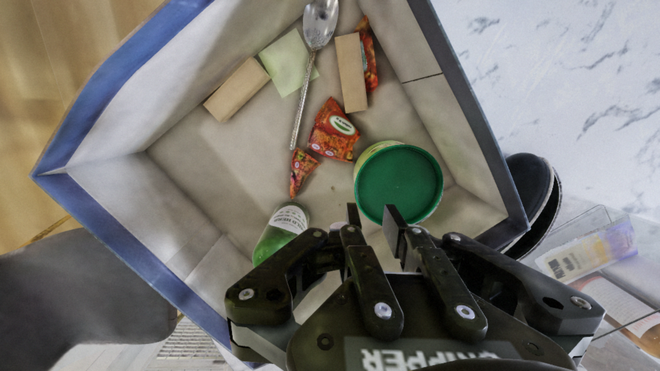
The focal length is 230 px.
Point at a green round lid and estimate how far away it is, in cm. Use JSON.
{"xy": [375, 185], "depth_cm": 23.2}
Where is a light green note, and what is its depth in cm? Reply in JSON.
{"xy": [285, 49], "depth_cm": 24.9}
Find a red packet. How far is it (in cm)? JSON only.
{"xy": [332, 145], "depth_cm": 27.7}
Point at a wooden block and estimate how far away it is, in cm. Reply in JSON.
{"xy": [352, 101], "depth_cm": 25.4}
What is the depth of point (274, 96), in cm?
26.6
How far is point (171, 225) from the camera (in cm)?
26.1
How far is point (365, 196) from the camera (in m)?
0.236
